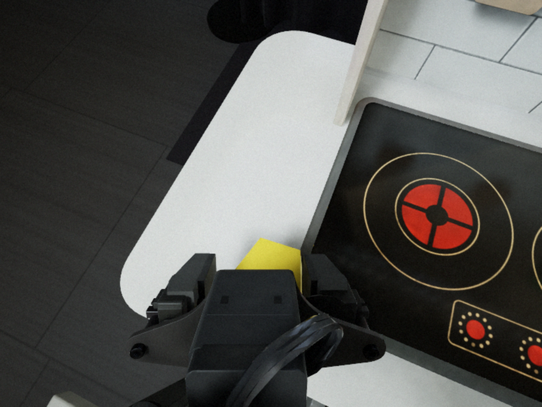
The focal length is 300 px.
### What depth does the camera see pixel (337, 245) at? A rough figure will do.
About 8 in.

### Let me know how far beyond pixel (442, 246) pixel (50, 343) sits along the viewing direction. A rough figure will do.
About 19 in.

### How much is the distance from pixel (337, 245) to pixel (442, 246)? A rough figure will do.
About 3 in.

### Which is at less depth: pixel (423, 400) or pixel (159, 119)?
Pixel (423, 400).

